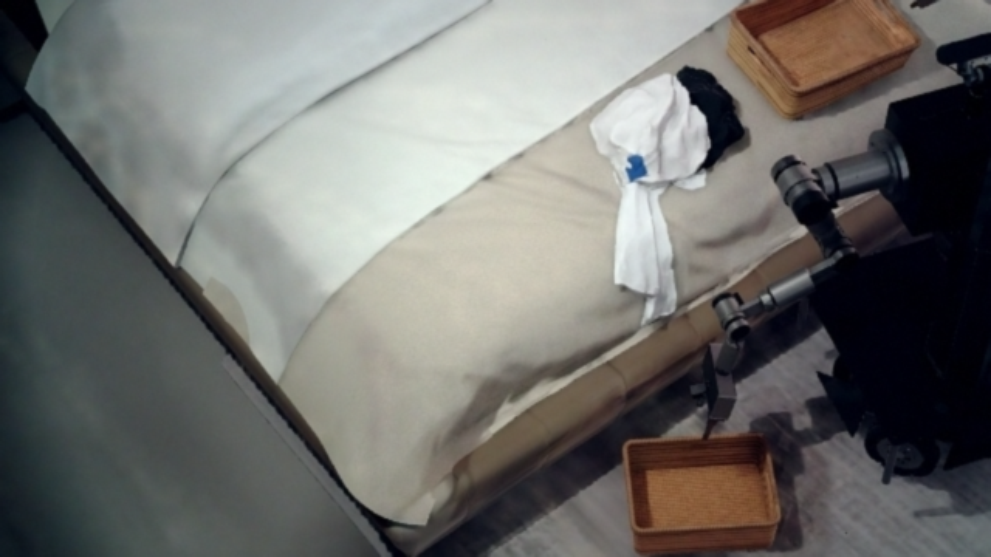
**Question:** Does the white clothes seen at (644, 126) measure less than 1.6 ft from side to side? Return a boolean.
**Answer:** true

**Question:** Distance of the white clothes seen at (644, 126) from the lens?
**Answer:** 13.6 ft

